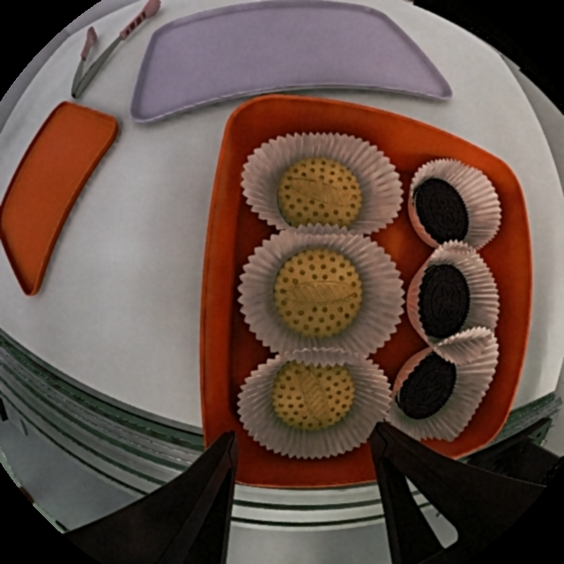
The depth of the yellow cookie near (326, 309) is 4.8 inches.
Relative to my fingers, the white paper cup near (382, 182) is on my right.
Compared with the jaws, the orange box lid near (30, 211) is off to the left.
